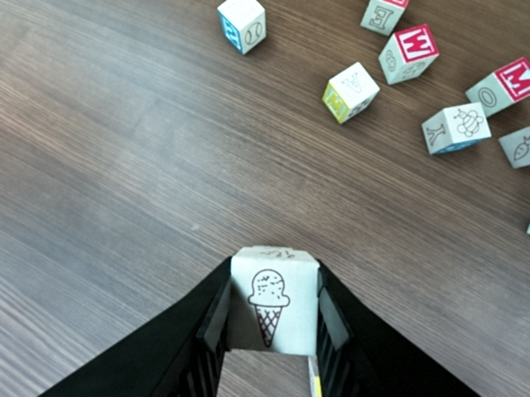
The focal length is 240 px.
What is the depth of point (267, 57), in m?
0.24
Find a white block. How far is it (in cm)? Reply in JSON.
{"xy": [262, 310], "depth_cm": 7.8}
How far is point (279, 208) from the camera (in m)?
0.22
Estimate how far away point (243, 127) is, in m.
0.23
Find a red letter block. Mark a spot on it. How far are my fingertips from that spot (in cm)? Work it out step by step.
Where the fingertips would meet: pixel (274, 269), depth ~ 9.6 cm
Red letter block: pixel (411, 45), depth ~ 19.9 cm
Ahead = object depth - fingertip depth = 19.9 - 9.6 = 10.3 cm
Right of the fingertips ~ 12.0 cm
Down from the fingertips ~ -15.8 cm
Straight-line distance = sqrt(ahead**2 + right**2 + down**2) = sqrt(10.3**2 + 12.0**2 + (-15.8)**2) = 22.4 cm
